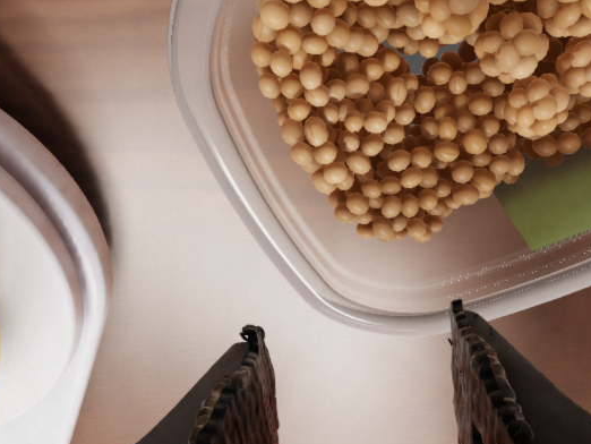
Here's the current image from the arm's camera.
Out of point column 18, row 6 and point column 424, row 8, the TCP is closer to point column 424, row 8.
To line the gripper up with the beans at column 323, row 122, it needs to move 0.8 cm to the left.
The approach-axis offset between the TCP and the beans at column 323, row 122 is 6.4 cm.
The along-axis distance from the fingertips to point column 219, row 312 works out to 10.7 cm.
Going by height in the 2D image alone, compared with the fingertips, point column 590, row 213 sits higher.
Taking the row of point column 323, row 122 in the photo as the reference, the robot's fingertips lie below it.
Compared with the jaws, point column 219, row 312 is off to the left.
